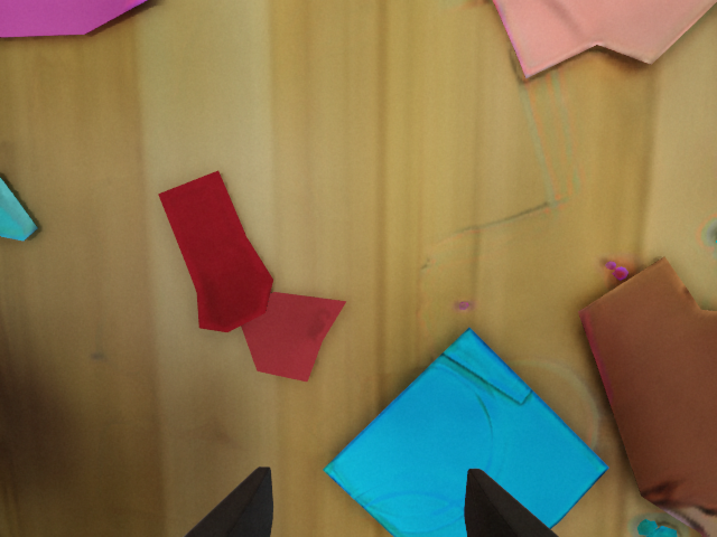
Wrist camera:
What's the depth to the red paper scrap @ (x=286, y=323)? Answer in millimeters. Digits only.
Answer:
187
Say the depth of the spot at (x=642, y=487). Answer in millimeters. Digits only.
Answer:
190
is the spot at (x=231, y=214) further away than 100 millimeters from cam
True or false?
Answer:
True
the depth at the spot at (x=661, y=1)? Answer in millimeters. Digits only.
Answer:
168
